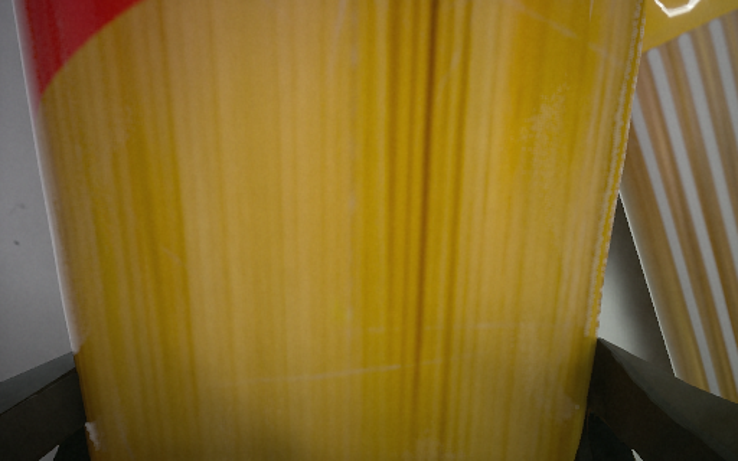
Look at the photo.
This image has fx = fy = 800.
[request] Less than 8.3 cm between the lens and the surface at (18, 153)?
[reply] No
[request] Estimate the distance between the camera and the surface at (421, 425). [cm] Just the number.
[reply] 11
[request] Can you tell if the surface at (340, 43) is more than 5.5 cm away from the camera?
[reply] Yes
